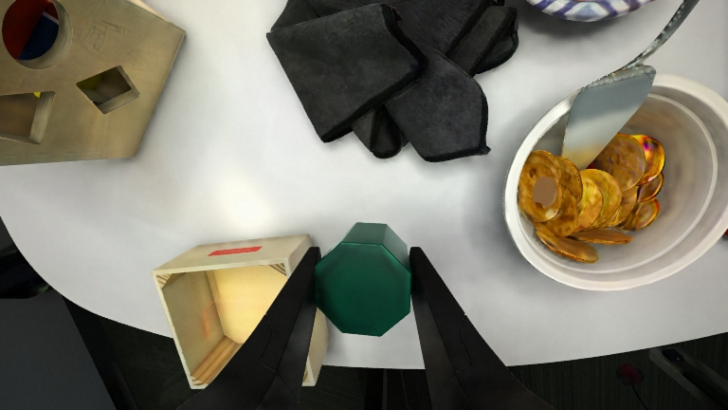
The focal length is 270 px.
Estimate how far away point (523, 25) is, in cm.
22.7
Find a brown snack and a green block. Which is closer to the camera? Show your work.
Brown snack: pixel (567, 248), depth ≈ 22.6 cm
Green block: pixel (361, 302), depth ≈ 10.5 cm
Depths: 10.5 < 22.6
Closer: green block
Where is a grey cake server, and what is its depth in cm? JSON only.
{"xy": [621, 100], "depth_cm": 17.9}
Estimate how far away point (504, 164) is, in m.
0.254
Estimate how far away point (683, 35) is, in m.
0.217
